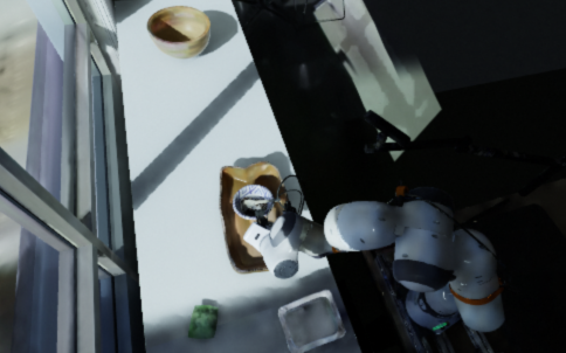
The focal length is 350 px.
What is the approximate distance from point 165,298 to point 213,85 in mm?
1000

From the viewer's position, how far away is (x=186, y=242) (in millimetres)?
1306

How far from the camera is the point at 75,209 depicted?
1291mm

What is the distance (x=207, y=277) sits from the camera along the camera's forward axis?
124.4 centimetres

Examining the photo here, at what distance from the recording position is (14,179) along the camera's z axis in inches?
33.88

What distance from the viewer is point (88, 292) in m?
1.149

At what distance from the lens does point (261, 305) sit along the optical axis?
120.2 centimetres

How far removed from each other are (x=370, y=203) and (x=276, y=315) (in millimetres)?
649

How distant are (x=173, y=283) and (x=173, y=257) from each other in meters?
0.091

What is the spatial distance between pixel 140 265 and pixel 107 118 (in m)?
1.038

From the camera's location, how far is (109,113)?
196.4 centimetres

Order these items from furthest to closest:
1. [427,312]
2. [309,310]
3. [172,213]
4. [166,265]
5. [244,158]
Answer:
1. [244,158]
2. [172,213]
3. [166,265]
4. [309,310]
5. [427,312]

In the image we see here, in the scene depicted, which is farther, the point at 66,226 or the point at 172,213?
the point at 172,213

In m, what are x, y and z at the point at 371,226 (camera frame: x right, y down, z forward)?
(0.178, 0.099, 0.694)

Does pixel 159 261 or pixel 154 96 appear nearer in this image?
pixel 159 261

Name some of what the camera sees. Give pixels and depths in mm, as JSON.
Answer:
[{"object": "green packet", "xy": [204, 324], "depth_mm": 1143}, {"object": "round wooden bowl", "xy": [181, 23], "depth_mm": 1852}, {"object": "patterned bowl", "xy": [257, 193], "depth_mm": 1345}]

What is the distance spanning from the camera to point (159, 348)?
3.688 ft

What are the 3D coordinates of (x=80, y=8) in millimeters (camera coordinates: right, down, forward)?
(-994, -827, 1766)
